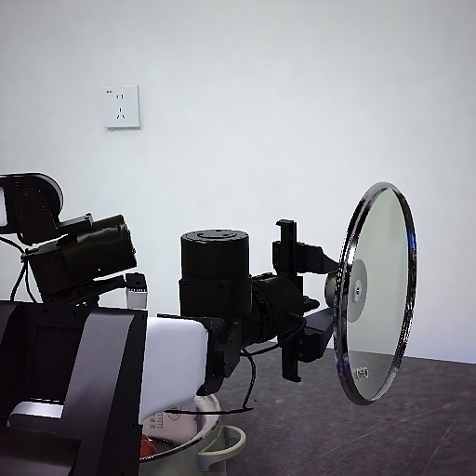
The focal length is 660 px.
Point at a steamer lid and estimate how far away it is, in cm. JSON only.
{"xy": [372, 288], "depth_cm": 74.7}
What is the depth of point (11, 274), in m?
1.62
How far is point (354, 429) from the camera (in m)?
1.01
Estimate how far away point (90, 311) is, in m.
0.32
